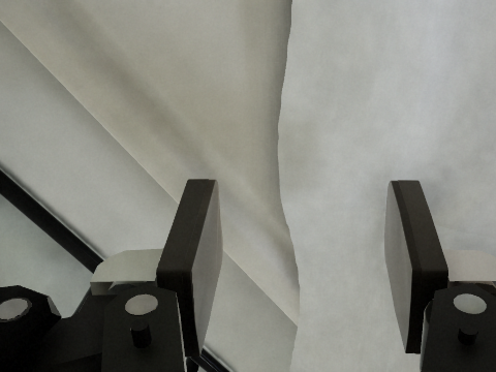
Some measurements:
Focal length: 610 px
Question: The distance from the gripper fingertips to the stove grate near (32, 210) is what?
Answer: 135mm

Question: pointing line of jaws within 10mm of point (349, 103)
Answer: no

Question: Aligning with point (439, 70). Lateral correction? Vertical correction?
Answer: right 34mm, up 27mm

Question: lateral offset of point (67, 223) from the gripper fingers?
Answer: left 93mm

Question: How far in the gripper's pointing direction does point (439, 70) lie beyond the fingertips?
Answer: 24mm

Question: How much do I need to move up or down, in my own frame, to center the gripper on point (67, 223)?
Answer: down 53mm

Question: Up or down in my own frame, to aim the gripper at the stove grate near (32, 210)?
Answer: down

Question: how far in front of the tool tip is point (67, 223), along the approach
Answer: 75mm

